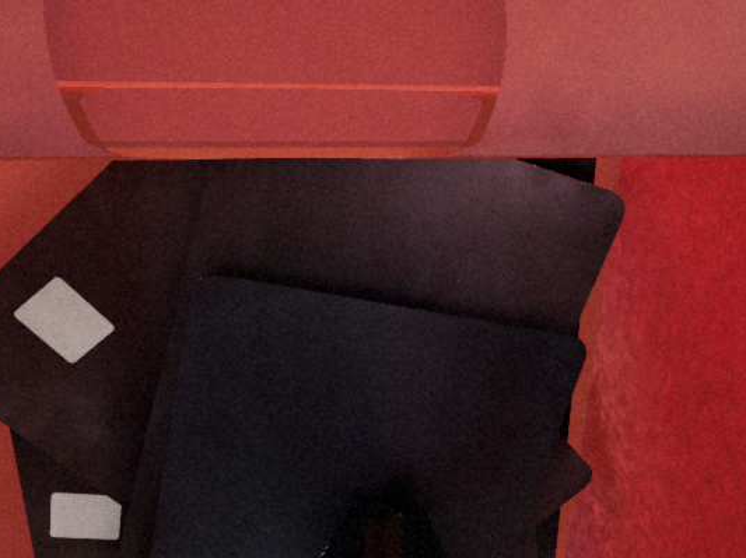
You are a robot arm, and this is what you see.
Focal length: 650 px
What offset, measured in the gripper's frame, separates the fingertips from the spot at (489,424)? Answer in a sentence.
The three-part move needed to put the fingertips on the spot at (489,424) is 0.6 inches right, 0.6 inches up and 0.2 inches forward.

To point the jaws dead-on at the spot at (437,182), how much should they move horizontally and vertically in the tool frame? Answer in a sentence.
To aim the arm at the spot at (437,182), jog it 0.2 inches right and 2.0 inches up.

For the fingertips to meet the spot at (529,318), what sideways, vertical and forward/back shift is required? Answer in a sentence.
The displacement from the fingertips to the spot at (529,318) in the end-effector frame is 0.8 inches right, 1.2 inches up and 0.4 inches forward.

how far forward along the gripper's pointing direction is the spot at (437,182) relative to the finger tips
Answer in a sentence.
Along the tool axis, the spot at (437,182) sits beyond the tool tip by 0.4 inches.

